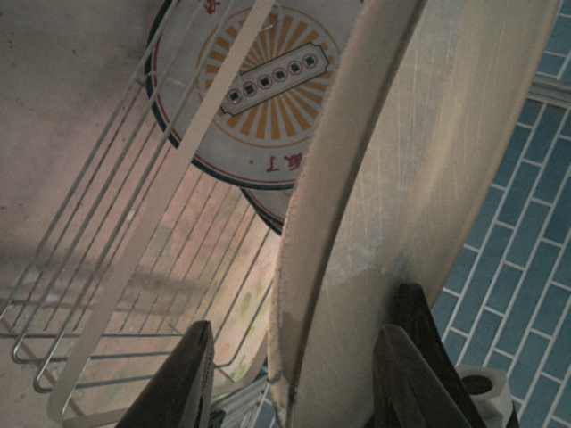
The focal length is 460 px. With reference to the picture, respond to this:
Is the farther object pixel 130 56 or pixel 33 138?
pixel 130 56

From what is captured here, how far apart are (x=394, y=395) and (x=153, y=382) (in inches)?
1.72

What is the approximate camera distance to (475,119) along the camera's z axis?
219 mm

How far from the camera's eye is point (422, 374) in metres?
0.08

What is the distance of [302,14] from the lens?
1.142ft

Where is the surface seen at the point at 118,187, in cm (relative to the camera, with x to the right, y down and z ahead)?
(-13.8, -2.2, 38.1)

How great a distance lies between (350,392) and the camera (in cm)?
17.9

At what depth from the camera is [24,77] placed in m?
0.28

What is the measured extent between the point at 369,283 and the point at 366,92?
0.13 m

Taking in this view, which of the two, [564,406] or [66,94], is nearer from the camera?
[66,94]

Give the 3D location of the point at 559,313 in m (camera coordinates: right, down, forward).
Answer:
(0.482, 0.175, 0.808)

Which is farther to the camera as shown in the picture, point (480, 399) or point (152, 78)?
point (152, 78)

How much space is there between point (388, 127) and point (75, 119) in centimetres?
26.2

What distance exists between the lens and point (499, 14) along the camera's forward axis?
7.14 inches

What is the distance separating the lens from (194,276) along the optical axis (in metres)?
0.55

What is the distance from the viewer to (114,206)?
386 mm

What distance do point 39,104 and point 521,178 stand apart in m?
0.82
